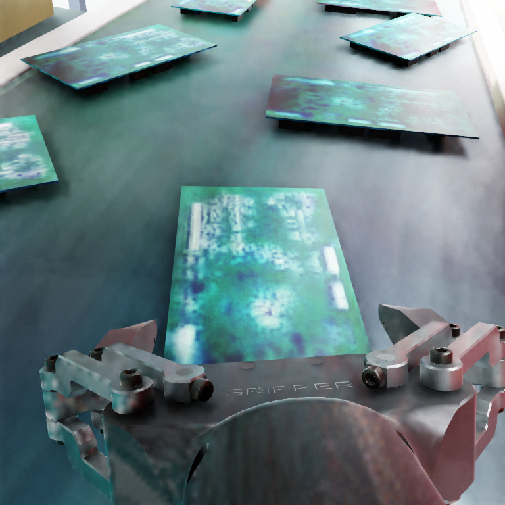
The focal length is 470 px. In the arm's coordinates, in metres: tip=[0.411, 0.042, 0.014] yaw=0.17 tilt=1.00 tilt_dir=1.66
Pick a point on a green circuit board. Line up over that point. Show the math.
Green circuit board: pixel (104, 60)
Spot straight below the gripper: (263, 319)
Gap right in the image ≈ -0.137 m
Gap up in the image ≈ 0.346 m
Image right, in the arm's axes = (cos(yaw), sin(yaw)) = (cos(0.17), sin(0.17)) = (0.986, 0.169)
Image up, in the arm's axes = (-sin(yaw), cos(yaw)) = (-0.169, 0.986)
Move = gap right × image right + gap up × image up = -0.137 × (0.986, 0.169) + 0.346 × (-0.169, 0.986) = (-0.194, 0.318) m
Target = tip + move = (0.411, 0.042) + (-0.194, 0.318) = (0.217, 0.360) m
Distance to move = √((-0.194)² + 0.318²) = 0.373 m
Lined up before the move (within 0.02 m)? 0.373 ≥ 0.02, so no
